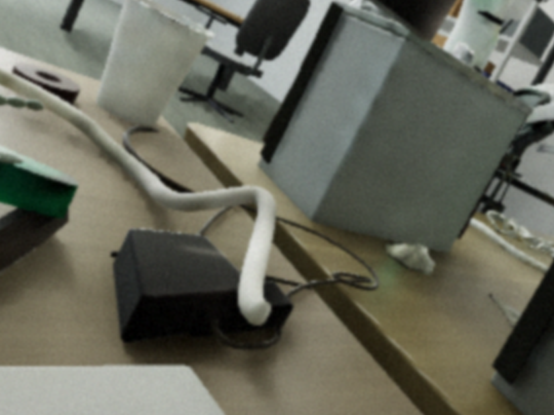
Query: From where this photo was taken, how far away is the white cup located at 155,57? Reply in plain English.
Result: About 0.545 m from the camera.
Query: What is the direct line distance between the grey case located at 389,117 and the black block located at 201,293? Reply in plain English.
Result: Roughly 0.299 m in a straight line.
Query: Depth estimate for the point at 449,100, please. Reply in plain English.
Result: 0.529 m.
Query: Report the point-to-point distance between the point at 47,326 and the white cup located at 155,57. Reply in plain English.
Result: That's roughly 0.349 m.
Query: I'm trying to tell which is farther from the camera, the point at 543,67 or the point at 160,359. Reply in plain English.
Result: Farther: the point at 543,67
